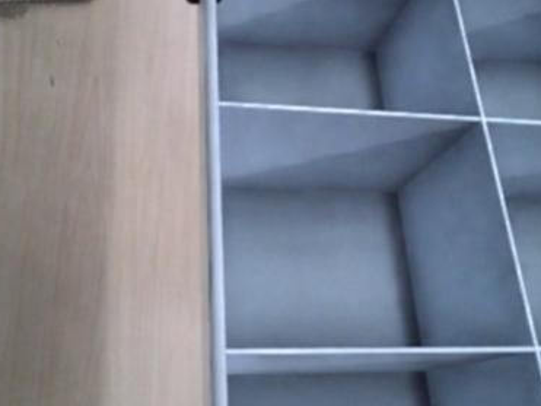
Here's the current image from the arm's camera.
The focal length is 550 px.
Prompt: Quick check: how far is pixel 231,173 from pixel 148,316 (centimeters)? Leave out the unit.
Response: 24.9

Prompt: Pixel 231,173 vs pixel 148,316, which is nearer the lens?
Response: pixel 231,173

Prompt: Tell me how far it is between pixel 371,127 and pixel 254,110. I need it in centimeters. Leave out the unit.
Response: 3.5

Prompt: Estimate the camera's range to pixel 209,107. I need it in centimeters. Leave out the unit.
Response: 11.4

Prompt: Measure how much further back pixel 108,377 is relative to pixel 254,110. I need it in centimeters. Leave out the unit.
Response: 21.1

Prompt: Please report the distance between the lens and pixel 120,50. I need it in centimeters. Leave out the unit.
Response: 44.4

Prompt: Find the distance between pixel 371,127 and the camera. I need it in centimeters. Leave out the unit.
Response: 15.7

